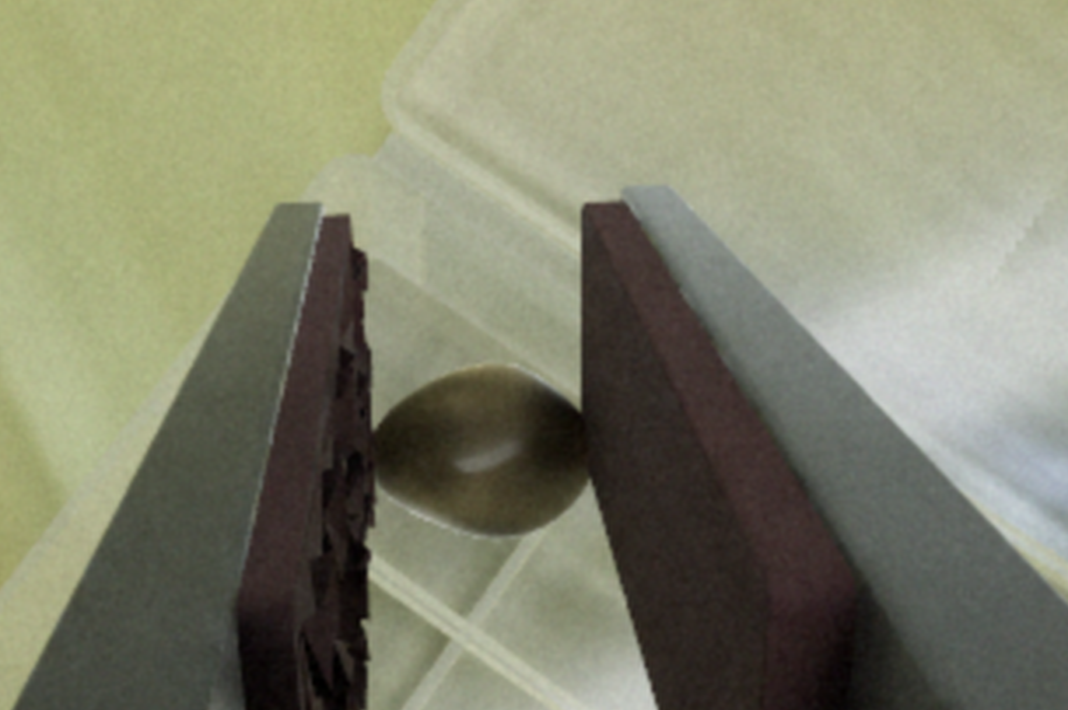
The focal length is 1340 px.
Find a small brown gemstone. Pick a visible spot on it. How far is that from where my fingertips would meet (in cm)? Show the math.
Where the fingertips would meet: pixel (476, 333), depth ~ 9.9 cm
Small brown gemstone: pixel (474, 421), depth ~ 9.6 cm
Forward = object depth - fingertip depth = 9.6 - 9.9 = -0.3 cm
Right of the fingertips ~ 0.0 cm
Down from the fingertips ~ 0.7 cm
Total distance = sqrt(forward**2 + right**2 + down**2) = sqrt((-0.3)**2 + 0.0**2 + 0.7**2) = 0.8 cm
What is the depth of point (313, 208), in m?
0.094
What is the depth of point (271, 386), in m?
0.063
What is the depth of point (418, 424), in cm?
9.6
